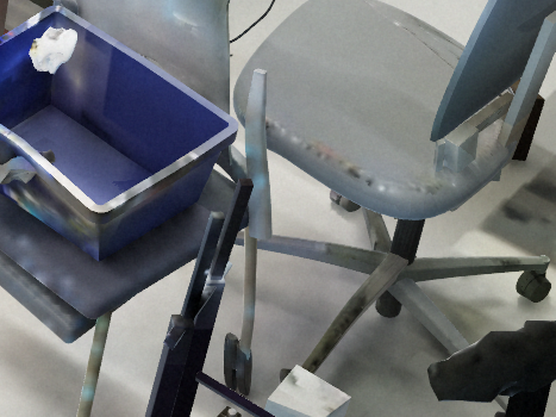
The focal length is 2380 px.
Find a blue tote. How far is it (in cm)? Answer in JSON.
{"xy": [44, 95], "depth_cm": 428.1}
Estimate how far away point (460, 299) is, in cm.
484.0
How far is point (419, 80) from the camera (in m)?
4.491
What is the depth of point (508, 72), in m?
4.325
